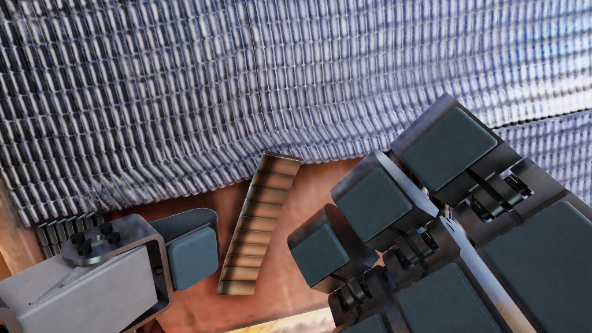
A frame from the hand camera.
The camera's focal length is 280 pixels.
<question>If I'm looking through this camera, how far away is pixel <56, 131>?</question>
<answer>0.106 m</answer>
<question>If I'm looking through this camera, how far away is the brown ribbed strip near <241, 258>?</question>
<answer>0.137 m</answer>
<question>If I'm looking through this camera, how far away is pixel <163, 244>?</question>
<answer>0.101 m</answer>
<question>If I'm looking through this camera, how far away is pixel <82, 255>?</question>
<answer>0.086 m</answer>
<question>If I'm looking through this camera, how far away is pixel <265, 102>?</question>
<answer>0.112 m</answer>
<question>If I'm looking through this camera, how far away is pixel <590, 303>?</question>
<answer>0.058 m</answer>
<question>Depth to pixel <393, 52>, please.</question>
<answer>0.114 m</answer>
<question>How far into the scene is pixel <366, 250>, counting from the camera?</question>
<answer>0.116 m</answer>
